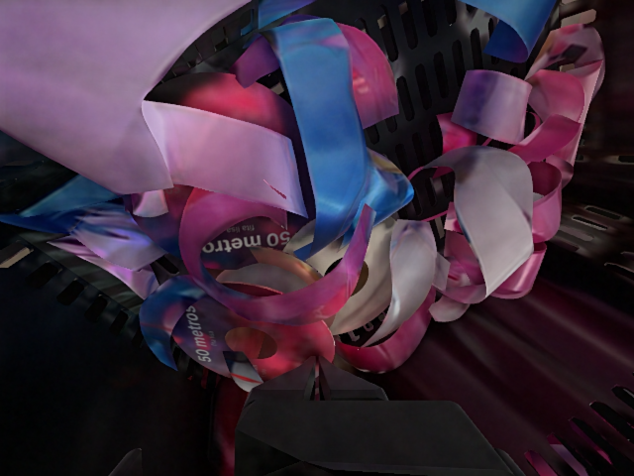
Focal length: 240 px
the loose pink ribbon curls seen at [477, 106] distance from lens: 0.138 meters
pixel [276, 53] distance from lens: 0.091 meters
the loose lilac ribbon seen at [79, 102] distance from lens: 0.057 meters
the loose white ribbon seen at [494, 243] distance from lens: 0.132 meters
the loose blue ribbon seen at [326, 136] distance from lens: 0.104 meters
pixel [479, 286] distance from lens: 0.178 meters
